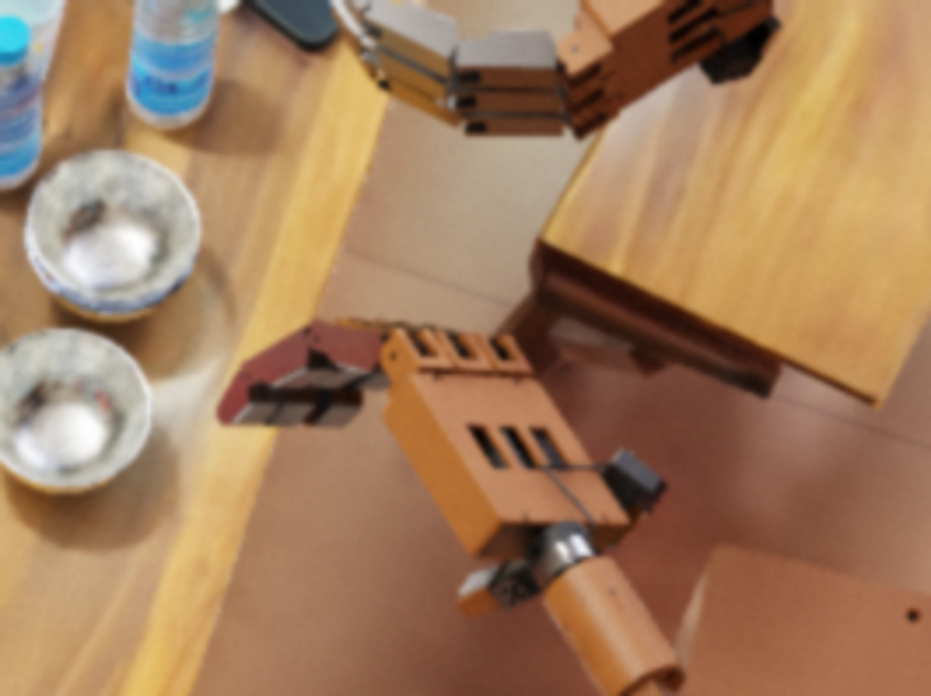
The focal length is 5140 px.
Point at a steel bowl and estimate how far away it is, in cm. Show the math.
Pixel: (68, 410)
Opposite edges: (3, 348), (123, 468)
Size in the image = sqrt((123 - 3)**2 + (468 - 348)**2) = 170 px
Real size ~ 11.5 cm
Distance = focal length * real size / size in the image = 5140 * 11.5 / 170 = 347.7 cm
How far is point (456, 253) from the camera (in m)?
4.452
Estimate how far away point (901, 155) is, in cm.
397.2
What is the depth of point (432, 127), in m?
4.497
